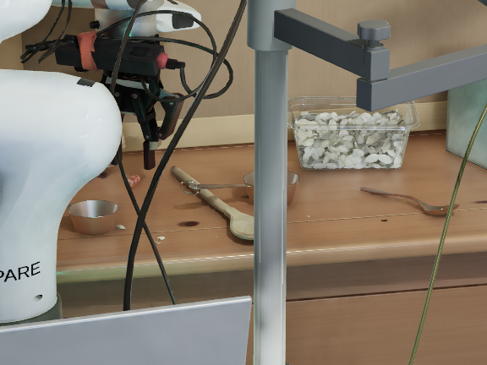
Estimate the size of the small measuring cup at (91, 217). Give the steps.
Actual size: about 5.4 cm
Edges: (71, 217), (115, 217)
Size in the image = 115 - 71 = 44 px
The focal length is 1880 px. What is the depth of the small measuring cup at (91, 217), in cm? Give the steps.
Distance from the camera = focal length * actual size / size in the image = 1880 * 5.4 / 44 = 230.7 cm
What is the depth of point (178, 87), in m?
2.57
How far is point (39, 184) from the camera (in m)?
1.85
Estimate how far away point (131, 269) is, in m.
1.91
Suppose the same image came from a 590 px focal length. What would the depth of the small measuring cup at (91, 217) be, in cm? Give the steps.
Distance from the camera = focal length * actual size / size in the image = 590 * 5.4 / 44 = 72.4 cm
